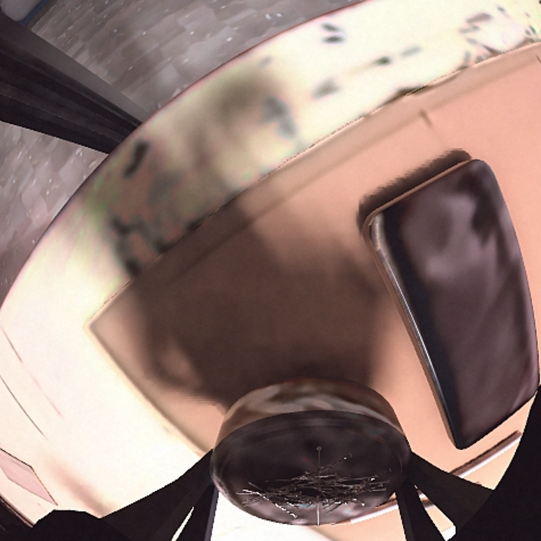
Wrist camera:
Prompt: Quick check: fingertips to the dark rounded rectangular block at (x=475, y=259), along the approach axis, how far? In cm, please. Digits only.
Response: 1.8

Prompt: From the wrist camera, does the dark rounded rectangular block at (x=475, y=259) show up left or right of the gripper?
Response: right

